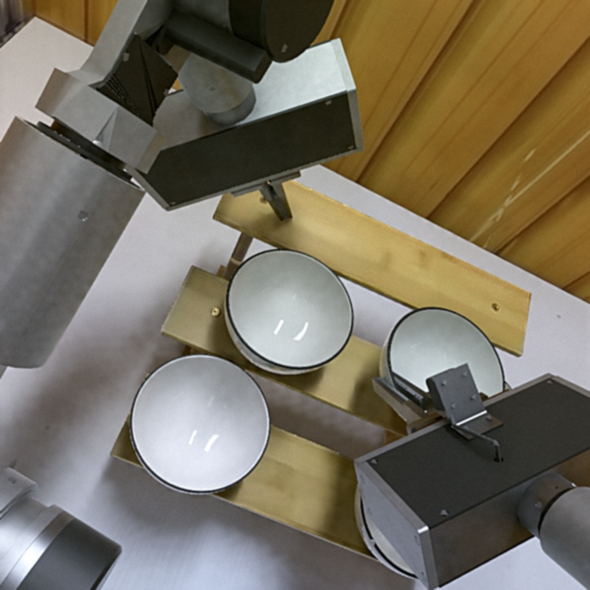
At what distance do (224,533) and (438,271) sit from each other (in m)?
0.336

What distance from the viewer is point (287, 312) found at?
555mm

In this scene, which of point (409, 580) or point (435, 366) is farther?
point (409, 580)

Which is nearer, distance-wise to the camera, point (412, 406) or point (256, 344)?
point (412, 406)

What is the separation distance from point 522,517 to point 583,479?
48 millimetres

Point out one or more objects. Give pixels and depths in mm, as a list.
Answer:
- white bowl (208, 421): 534 mm

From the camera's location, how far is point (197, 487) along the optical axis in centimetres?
48.0

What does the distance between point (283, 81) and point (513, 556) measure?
57.8 centimetres

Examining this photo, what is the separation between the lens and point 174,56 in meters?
0.257

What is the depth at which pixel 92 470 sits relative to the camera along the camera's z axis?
0.570 meters

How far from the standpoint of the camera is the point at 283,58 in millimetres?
242

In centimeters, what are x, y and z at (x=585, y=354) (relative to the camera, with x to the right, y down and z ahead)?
(41.5, 8.5, 83.8)

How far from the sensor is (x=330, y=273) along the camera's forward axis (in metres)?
0.530

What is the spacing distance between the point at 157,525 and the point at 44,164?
0.438m

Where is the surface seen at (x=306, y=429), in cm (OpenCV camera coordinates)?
(1.3, 15.1, 65.7)

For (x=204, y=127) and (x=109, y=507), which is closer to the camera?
(x=204, y=127)

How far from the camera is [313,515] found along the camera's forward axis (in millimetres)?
538

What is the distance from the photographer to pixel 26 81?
0.753 metres
